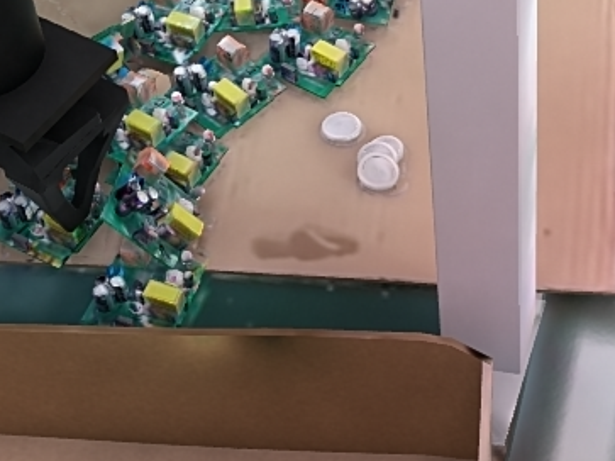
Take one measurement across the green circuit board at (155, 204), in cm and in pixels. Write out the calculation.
Actual size ≈ 4.8 cm
Edge pixels: (117, 176), (199, 236)
Size in the image = √((199 − 117)² + (236 − 176)²) = 102 px
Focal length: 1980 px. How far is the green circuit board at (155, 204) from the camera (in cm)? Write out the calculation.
Distance from the camera = focal length × actual size ÷ size in the image = 1980 × 4.8 ÷ 102 = 93.2 cm
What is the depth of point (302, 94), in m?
1.03
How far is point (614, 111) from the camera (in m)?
1.02
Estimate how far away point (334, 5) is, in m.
1.06
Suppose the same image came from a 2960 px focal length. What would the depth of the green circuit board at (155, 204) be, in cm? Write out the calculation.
Distance from the camera = focal length × actual size ÷ size in the image = 2960 × 4.8 ÷ 102 = 139.3 cm
